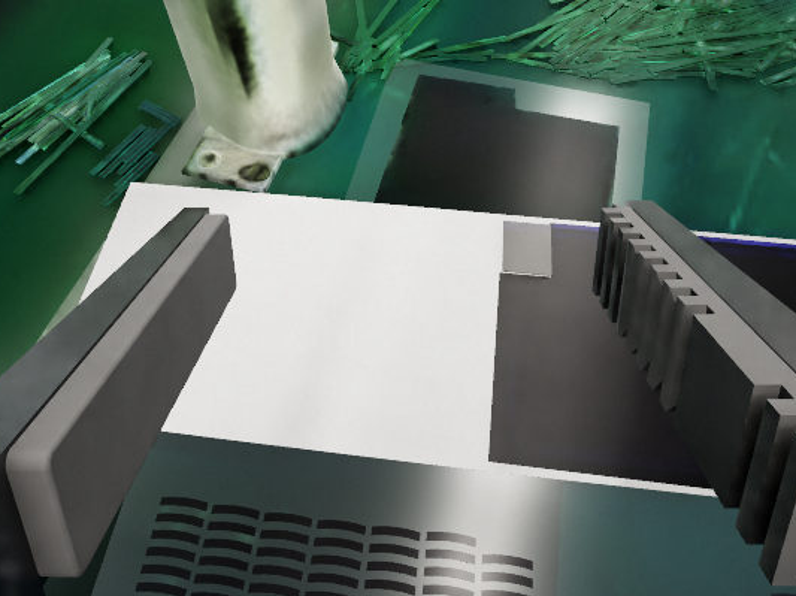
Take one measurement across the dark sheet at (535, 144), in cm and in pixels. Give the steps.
True size ≈ 12.2 cm
Opposite edges: (369, 129), (644, 154)
Size in pixels = √((644 − 369)² + (154 − 129)²) = 276 px
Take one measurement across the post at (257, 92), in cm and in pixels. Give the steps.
True size ≈ 6.9 cm
Opposite edges: (195, 99), (346, 83)
Size in pixels = √((346 − 195)² + (99 − 83)²) = 152 px
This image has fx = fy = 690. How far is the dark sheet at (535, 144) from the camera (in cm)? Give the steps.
Distance = focal length × true size / size in pixels = 690 × 12.2 / 276 = 30.5 cm
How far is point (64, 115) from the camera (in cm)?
33.2
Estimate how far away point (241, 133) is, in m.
0.301
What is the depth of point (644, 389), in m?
0.241
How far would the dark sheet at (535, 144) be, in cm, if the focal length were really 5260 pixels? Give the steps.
Distance = focal length × true size / size in pixels = 5260 × 12.2 / 276 = 232.5 cm
